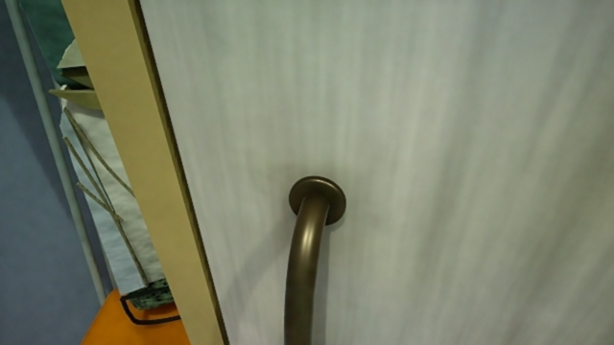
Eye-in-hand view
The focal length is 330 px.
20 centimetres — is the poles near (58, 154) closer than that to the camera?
No
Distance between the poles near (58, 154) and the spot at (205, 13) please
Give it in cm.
The spot at (205, 13) lies at a distance from the poles near (58, 154) of about 45.8 centimetres.
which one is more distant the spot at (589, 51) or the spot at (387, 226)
Comparing how far the spot at (589, 51) and the spot at (387, 226) are from the camera, the farther is the spot at (387, 226).
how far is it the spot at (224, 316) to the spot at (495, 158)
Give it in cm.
The Euclidean distance from the spot at (224, 316) to the spot at (495, 158) measures 13.1 centimetres.
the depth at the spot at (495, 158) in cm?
From the viewpoint of this photo, the spot at (495, 158) is 8.2 centimetres away.
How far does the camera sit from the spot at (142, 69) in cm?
Judging by eye, the spot at (142, 69) is 9.2 centimetres from the camera.
